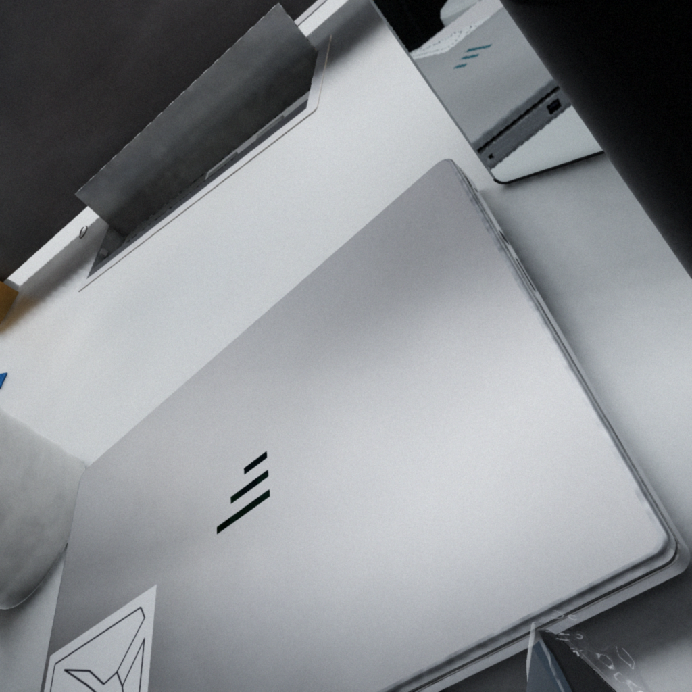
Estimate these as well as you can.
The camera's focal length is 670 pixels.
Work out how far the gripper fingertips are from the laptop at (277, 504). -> Approximately 19.0 cm.
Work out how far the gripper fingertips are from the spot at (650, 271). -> Approximately 20.8 cm.
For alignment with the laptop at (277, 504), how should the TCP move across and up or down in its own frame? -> 0.7 cm to the left, 8.8 cm down.
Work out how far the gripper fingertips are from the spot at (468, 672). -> Approximately 12.6 cm.
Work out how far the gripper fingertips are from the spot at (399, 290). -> Approximately 22.1 cm.
